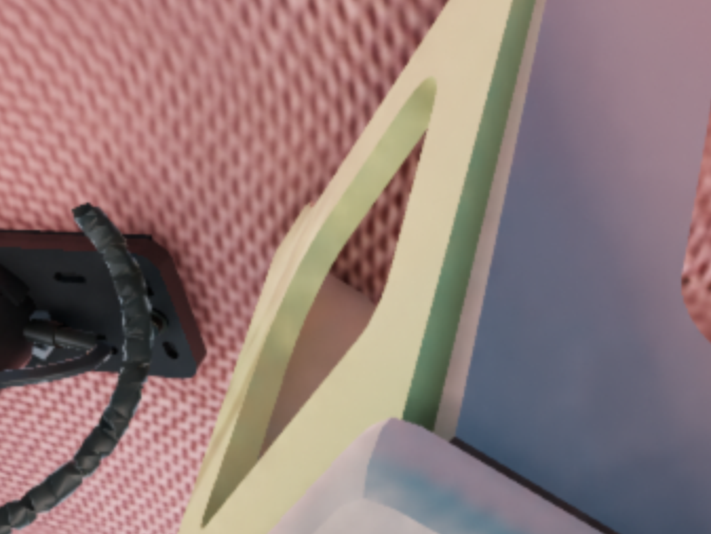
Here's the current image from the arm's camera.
deeper of the spot at column 492, row 275 and the spot at column 163, row 501: spot at column 163, row 501
the spot at column 294, row 106 camera distance (centimeters): 33.5
closer one (the spot at column 410, row 226, the spot at column 695, row 465): spot at column 695, row 465
